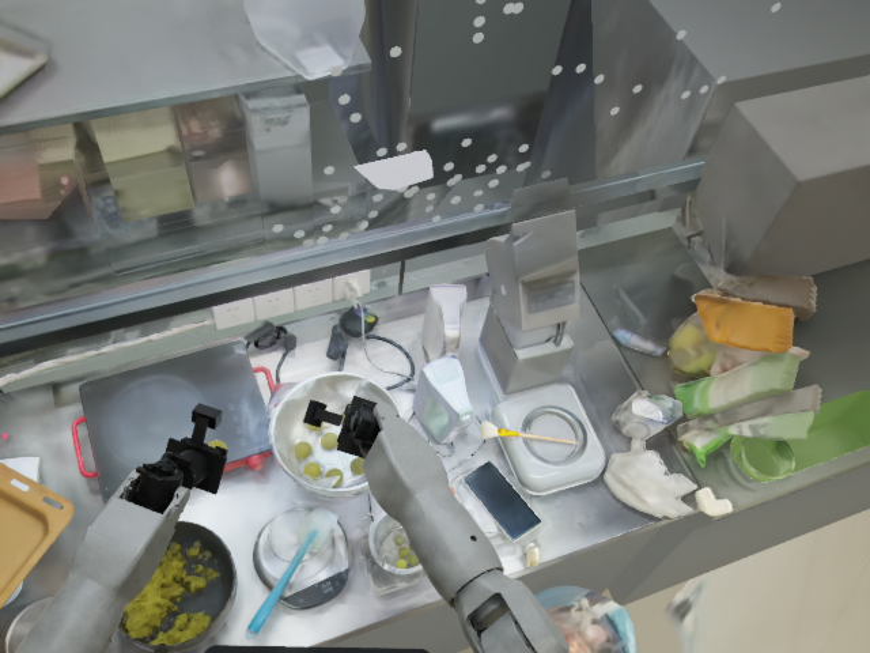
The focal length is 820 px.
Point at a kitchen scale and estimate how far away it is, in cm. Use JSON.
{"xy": [306, 581], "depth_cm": 152.5}
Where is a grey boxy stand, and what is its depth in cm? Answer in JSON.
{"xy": [518, 308], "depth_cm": 158.7}
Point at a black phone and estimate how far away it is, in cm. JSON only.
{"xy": [509, 504], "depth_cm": 162.4}
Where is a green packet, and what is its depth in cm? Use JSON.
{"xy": [791, 431], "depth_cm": 176.6}
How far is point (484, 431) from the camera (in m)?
1.705
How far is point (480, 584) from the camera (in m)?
1.143
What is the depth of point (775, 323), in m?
1.815
